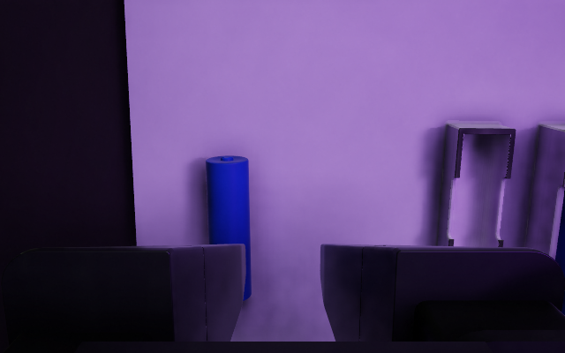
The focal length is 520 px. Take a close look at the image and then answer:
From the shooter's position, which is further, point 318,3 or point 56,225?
point 56,225

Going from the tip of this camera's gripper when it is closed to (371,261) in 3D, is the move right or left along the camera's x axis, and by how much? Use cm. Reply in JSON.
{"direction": "right", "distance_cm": 1.7}

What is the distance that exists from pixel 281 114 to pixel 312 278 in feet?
0.203

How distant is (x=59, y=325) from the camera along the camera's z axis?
0.292ft

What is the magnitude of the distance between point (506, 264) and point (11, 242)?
177 mm

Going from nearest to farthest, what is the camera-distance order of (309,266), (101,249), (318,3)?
1. (101,249)
2. (318,3)
3. (309,266)

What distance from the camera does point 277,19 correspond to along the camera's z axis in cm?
17.1

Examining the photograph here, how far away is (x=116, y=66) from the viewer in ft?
0.593

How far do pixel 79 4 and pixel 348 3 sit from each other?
0.091m

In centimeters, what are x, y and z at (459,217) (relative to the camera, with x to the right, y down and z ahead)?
(6.4, 1.5, 18.6)

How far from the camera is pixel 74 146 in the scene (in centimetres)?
18.7

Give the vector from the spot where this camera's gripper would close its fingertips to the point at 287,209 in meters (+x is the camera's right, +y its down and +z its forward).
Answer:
(0.002, -0.013, 0.025)

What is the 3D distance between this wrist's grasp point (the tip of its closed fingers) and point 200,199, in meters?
0.042

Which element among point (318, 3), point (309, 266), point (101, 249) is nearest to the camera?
point (101, 249)

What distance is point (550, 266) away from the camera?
0.285 ft

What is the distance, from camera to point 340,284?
0.127 m

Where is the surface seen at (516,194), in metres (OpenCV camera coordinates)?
(0.084, 0.006, 0.185)

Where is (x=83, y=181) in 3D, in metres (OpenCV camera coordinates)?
(-0.073, 0.002, 0.190)

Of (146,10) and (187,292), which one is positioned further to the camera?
(146,10)

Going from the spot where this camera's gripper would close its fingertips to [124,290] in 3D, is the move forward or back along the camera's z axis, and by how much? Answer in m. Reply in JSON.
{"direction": "back", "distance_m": 0.073}

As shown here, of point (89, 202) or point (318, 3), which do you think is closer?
point (318, 3)

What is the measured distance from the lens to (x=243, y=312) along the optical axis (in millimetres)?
194

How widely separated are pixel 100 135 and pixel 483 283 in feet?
0.473

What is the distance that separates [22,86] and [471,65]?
0.156 m

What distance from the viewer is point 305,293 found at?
0.633 feet

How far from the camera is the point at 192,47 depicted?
0.568 feet

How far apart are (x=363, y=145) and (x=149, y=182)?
7.7 centimetres
